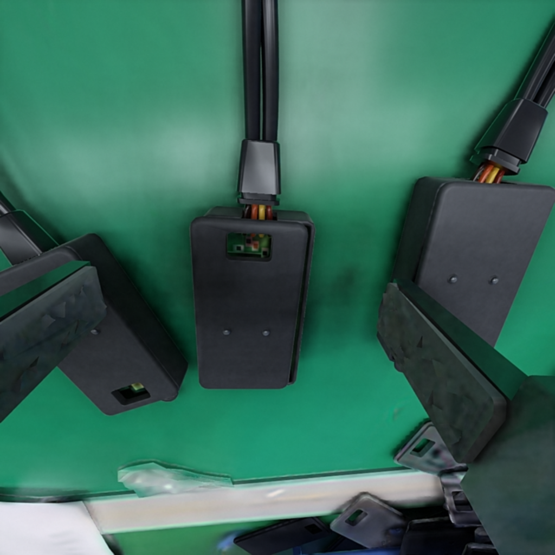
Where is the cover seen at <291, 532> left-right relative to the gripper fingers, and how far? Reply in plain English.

The lateral shift required before the jaws line up with the cover seen at <291, 532> is 2.0 centimeters to the right.

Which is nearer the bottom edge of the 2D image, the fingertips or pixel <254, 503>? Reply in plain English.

Pixel <254, 503> is nearer the bottom of the 2D image than the fingertips.

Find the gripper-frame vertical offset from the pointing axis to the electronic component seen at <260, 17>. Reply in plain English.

In the gripper's frame, the vertical correction needed to align with the electronic component seen at <260, 17> is 6.3 centimeters up.

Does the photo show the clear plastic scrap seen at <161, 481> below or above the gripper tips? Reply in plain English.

In the photo, the clear plastic scrap seen at <161, 481> is below the gripper tips.

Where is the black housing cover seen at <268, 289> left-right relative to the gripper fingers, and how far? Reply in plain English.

The lateral shift required before the jaws line up with the black housing cover seen at <268, 289> is 0.6 centimeters to the right.

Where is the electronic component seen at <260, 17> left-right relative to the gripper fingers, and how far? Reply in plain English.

The lateral shift required before the jaws line up with the electronic component seen at <260, 17> is 0.5 centimeters to the right.

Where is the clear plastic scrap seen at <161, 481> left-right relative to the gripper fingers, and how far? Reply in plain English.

The lateral shift required before the jaws line up with the clear plastic scrap seen at <161, 481> is 5.7 centimeters to the left.

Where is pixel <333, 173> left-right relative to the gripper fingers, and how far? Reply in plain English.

The lateral shift required before the jaws line up with pixel <333, 173> is 2.8 centimeters to the right.

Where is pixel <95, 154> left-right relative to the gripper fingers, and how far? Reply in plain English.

The lateral shift required before the jaws line up with pixel <95, 154> is 4.8 centimeters to the left.

